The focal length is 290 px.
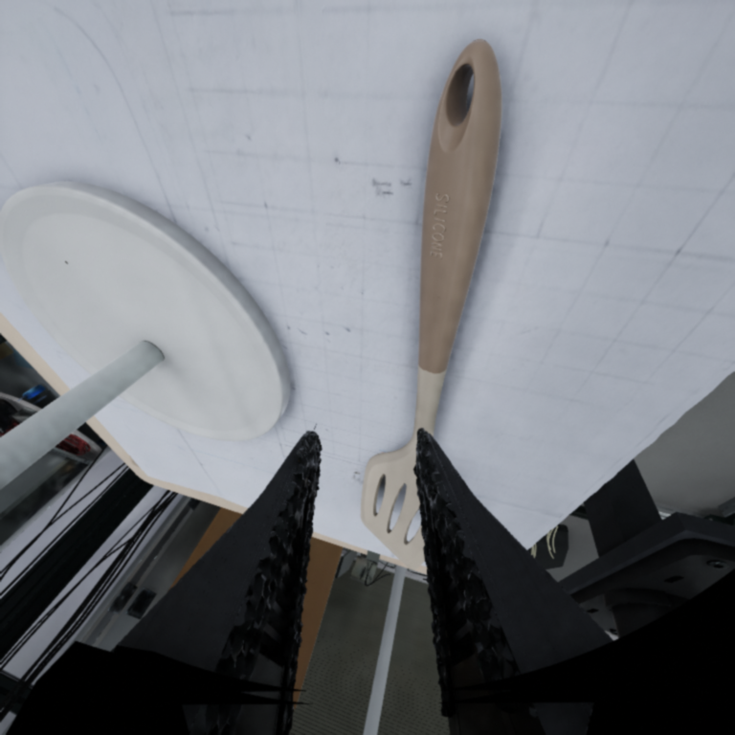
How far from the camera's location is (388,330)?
0.161 m

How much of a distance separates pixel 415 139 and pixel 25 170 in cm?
21.1

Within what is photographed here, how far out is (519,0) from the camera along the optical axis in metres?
0.080

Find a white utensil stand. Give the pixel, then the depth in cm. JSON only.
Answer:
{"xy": [72, 264], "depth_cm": 18.0}

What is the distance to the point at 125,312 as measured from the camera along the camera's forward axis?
194 millimetres

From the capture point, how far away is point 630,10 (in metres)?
0.077

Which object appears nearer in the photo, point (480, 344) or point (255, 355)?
point (480, 344)

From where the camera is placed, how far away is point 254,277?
0.162 metres

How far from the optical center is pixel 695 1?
7.3 centimetres

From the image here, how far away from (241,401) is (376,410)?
4.17 inches

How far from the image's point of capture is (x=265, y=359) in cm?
18.7

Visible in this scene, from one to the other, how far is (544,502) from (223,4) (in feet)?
1.029

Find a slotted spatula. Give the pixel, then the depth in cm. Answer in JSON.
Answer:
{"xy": [471, 179], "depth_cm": 9.1}

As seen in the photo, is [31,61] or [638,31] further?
[31,61]

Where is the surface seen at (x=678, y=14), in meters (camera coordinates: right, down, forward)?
(0.080, -0.091, 0.075)

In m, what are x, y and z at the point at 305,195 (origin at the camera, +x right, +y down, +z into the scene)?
(-0.027, -0.075, 0.128)

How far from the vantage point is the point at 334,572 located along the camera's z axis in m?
1.583

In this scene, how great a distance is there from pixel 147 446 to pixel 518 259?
44.5cm

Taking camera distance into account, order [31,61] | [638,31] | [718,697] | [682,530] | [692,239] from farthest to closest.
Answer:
[682,530], [31,61], [692,239], [638,31], [718,697]
